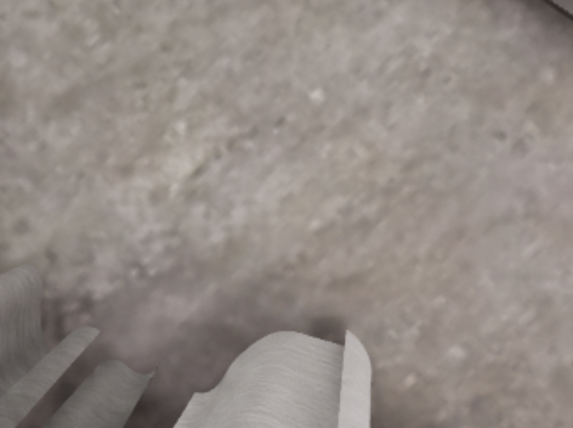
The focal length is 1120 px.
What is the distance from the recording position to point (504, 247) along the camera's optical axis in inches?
48.71

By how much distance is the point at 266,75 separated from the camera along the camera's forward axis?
1.227 m

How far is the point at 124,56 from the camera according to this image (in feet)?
4.034

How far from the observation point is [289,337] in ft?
3.860

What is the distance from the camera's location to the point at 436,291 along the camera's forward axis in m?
1.245

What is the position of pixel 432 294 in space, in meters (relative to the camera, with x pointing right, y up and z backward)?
(0.162, -0.089, -1.245)

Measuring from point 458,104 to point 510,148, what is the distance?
0.076 meters

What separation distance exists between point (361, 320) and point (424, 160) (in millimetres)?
191

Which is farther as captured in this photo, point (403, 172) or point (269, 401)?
point (403, 172)

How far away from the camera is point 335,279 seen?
4.092 feet

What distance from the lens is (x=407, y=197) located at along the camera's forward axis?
1.235m

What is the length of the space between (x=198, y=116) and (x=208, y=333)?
24.3 cm

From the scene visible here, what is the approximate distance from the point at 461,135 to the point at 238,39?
10.51 inches

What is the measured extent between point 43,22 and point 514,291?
600mm

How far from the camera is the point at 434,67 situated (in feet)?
4.001

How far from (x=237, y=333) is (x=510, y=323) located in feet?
0.997

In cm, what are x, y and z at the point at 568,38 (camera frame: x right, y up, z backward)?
(30.9, 19.2, -121.1)

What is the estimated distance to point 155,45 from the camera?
1227mm

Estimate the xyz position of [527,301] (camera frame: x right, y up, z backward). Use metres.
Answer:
(0.267, -0.097, -1.243)
